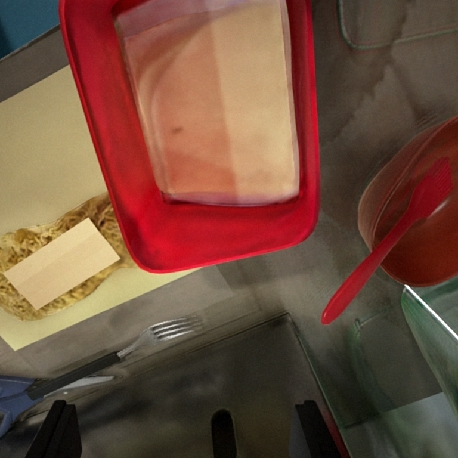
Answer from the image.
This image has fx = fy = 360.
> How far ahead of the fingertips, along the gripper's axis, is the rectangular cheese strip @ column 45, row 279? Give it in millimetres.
208
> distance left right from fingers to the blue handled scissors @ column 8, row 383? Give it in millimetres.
left 203
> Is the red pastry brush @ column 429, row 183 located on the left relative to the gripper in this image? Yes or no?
no
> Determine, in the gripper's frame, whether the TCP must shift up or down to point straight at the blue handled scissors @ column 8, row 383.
down
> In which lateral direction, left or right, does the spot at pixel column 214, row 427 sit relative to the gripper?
right
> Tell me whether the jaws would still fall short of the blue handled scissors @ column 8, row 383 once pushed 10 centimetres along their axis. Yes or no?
yes
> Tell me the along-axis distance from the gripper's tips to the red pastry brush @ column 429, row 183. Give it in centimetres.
20.6
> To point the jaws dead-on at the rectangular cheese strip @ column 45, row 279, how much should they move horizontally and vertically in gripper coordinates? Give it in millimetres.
left 137 / down 60
